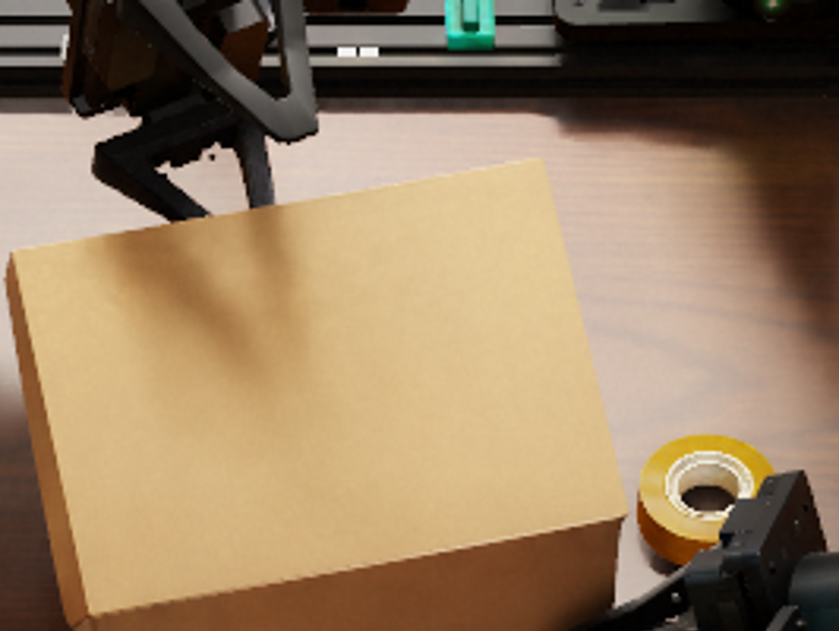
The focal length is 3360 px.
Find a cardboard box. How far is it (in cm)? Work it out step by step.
Location: (405, 537)
Opposite edges: (47, 517), (605, 409)
Apparent size = sqrt((605 - 47)**2 + (517 - 409)**2) = 568 px
Actual size ~ 20.2 cm
Depth = focal length * actual size / apparent size = 3360 * 20.2 / 568 = 119.5 cm
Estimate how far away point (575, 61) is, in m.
1.475
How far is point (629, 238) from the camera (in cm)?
143.0
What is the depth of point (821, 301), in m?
1.407
